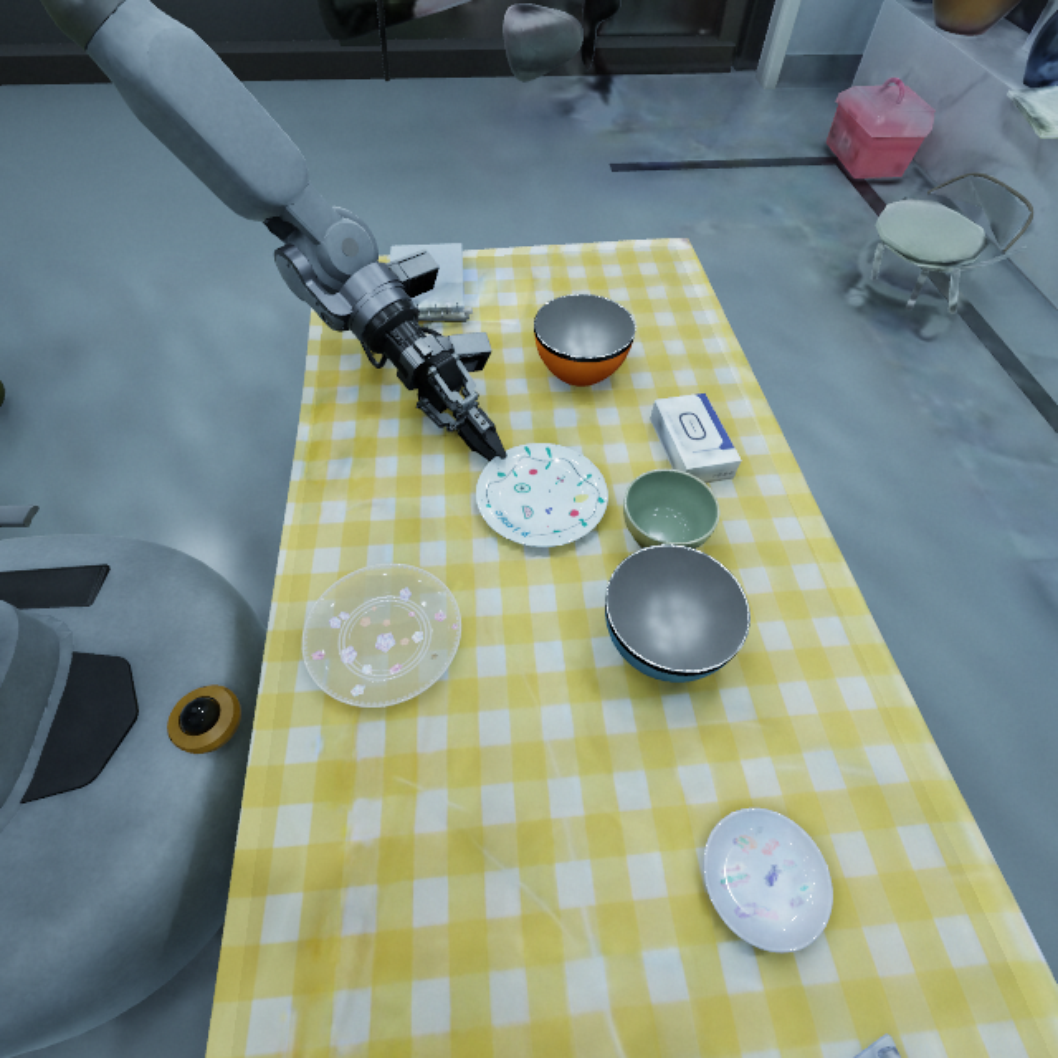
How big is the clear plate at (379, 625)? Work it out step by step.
Real size ≈ 14.4 cm
Edges: (302, 635), (461, 635)
Size in the image = 461 - 302 = 159 px
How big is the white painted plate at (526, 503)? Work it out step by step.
Real size ≈ 14.1 cm
Edges: (476, 495), (607, 495)
Size in the image = 607 - 476 = 131 px
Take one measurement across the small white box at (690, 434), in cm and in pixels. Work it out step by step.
Real size ≈ 11.2 cm
Edges: (671, 398), (716, 480)
Size in the image = √((716 - 671)² + (480 - 398)²) = 94 px
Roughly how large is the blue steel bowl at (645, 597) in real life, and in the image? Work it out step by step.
Real size ≈ 12.5 cm
Edges: (605, 613), (750, 613)
Size in the image = 750 - 605 = 145 px
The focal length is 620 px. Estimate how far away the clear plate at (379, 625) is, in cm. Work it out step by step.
Depth = focal length · real size / size in the image = 620 · 14.4 / 159 = 56.2 cm
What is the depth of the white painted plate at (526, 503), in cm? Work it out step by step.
Depth = focal length · real size / size in the image = 620 · 14.1 / 131 = 66.7 cm
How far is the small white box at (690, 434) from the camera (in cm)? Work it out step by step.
Depth = focal length · real size / size in the image = 620 · 11.2 / 94 = 73.9 cm
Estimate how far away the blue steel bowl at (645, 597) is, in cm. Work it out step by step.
Depth = focal length · real size / size in the image = 620 · 12.5 / 145 = 53.4 cm
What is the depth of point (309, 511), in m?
0.663
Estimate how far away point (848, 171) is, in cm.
190.6
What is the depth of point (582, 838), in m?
0.484
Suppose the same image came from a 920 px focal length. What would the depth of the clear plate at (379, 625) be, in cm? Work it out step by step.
Depth = focal length · real size / size in the image = 920 · 14.4 / 159 = 83.3 cm
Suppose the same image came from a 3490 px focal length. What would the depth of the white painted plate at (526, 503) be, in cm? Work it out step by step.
Depth = focal length · real size / size in the image = 3490 · 14.1 / 131 = 375.6 cm
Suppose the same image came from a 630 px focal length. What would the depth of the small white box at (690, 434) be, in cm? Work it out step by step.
Depth = focal length · real size / size in the image = 630 · 11.2 / 94 = 75.1 cm
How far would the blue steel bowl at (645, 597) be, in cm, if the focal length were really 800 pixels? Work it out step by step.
Depth = focal length · real size / size in the image = 800 · 12.5 / 145 = 69.0 cm
